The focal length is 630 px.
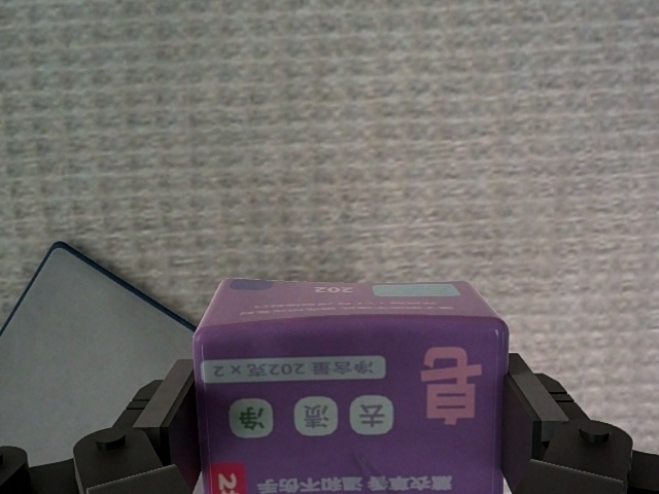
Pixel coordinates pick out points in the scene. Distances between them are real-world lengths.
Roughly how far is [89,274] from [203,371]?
12.3 cm

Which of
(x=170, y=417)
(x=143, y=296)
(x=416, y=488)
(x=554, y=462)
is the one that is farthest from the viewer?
(x=143, y=296)

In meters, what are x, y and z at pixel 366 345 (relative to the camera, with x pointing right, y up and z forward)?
(0.008, -0.021, 0.133)

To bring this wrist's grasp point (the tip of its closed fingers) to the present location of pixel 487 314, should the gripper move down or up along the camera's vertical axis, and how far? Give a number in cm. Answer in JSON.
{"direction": "up", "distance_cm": 2.1}

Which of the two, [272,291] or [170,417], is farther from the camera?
[272,291]

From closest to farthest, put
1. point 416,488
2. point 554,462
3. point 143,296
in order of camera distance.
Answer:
1. point 554,462
2. point 416,488
3. point 143,296

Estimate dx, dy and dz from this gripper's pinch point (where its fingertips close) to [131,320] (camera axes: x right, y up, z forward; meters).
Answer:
(-0.080, 0.007, 0.089)

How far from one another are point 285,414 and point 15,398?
162 millimetres

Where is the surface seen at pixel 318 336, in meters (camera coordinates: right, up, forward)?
(-0.002, -0.019, 0.132)

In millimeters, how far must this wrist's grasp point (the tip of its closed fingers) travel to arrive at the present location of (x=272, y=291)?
31

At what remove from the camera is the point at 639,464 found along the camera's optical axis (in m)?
0.11

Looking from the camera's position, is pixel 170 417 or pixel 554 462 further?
pixel 170 417

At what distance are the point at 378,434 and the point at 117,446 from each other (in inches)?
2.22

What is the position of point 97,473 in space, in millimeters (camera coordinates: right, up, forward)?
(-36, -35, 98)

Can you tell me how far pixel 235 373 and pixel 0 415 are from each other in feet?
0.54

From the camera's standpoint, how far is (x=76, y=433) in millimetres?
251

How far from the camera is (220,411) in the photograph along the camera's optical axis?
0.14 metres

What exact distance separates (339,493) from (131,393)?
13.4cm

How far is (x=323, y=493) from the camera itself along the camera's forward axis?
140mm

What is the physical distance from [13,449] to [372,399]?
6.9cm

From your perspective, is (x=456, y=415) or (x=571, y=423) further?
(x=456, y=415)

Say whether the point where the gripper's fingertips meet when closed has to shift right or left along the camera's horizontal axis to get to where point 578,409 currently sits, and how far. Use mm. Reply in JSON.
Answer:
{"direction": "right", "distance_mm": 45}

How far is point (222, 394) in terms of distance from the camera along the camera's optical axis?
0.441 feet

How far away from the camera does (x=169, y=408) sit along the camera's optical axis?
12.2 cm

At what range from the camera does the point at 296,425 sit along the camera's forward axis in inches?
5.37

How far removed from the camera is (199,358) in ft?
0.44

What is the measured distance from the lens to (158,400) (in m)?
0.12
